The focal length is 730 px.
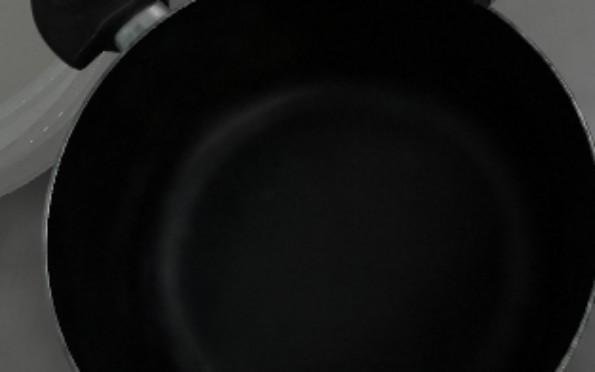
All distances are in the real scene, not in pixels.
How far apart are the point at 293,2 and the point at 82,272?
173 millimetres

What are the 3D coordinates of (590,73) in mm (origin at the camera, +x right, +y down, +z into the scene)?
(182, -70, 429)

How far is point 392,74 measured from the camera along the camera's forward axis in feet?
1.425

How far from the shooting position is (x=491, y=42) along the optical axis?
0.358 m

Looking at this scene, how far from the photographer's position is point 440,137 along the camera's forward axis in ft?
1.403

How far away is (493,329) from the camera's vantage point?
38.8 centimetres

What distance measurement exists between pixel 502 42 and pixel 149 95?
18.8cm

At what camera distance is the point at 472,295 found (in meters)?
0.396

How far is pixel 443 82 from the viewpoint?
42.1cm

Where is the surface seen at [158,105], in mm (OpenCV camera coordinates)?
(-75, -46, 407)

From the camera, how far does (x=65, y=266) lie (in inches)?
13.60

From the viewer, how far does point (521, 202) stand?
401 mm

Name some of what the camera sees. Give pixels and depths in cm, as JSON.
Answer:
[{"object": "black cooking pot", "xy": [371, 192], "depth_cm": 42.3}]
